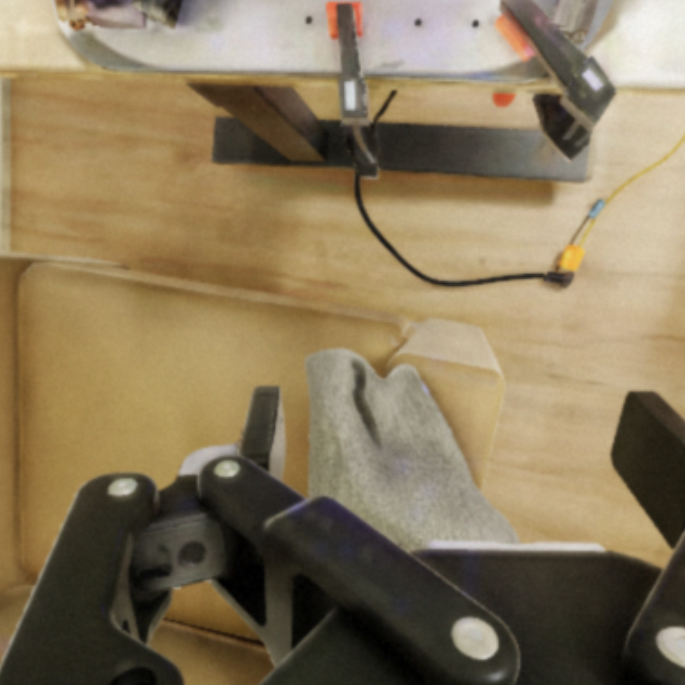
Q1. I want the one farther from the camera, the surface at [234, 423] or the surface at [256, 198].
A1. The surface at [256, 198] is farther.

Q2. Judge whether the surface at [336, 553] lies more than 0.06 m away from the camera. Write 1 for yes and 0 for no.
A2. 1

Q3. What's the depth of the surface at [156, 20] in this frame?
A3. Its depth is about 0.507 m.

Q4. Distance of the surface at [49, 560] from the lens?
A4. I'd say 0.087 m.

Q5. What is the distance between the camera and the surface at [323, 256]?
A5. About 1.273 m from the camera.

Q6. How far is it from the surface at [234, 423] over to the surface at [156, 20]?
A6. The distance is about 0.472 m.

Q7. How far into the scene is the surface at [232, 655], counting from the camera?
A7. Its depth is about 0.850 m.

